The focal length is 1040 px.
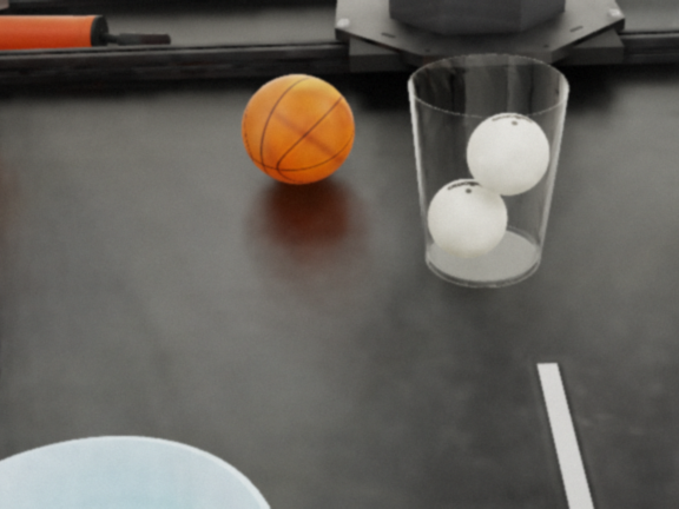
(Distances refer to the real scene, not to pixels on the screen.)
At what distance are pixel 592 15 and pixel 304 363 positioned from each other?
0.397 m

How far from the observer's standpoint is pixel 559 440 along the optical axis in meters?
0.413

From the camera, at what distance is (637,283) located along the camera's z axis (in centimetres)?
50.4

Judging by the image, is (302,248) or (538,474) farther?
(302,248)

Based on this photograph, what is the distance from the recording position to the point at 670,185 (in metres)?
0.585

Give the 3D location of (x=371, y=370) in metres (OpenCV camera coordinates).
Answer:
(0.014, 0.051, 0.456)

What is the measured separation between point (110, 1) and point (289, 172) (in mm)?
395

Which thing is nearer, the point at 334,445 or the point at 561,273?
the point at 334,445

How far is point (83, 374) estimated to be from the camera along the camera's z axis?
46.4cm

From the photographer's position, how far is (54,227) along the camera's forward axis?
1.889 feet

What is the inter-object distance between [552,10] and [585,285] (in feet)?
0.968

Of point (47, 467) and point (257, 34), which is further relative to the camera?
point (257, 34)

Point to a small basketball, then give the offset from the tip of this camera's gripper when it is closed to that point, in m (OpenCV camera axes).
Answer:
[296,120], offset (-0.030, -0.077, 0.461)

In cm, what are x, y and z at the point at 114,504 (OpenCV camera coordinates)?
(-5.5, 6.2, 25.7)

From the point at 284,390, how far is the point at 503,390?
0.094 meters

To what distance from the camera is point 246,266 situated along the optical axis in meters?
0.533

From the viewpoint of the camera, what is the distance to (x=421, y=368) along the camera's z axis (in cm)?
45.6

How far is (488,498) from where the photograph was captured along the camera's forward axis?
15.29 inches
